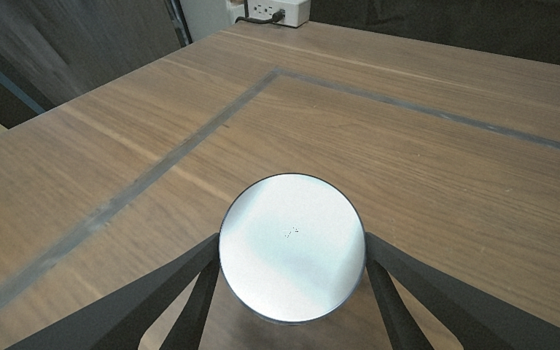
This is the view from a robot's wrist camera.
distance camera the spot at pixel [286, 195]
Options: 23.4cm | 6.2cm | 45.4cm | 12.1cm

12.1cm

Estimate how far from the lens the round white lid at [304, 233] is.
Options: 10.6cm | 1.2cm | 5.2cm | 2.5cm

10.6cm

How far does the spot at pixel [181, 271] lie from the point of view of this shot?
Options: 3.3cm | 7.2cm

7.2cm

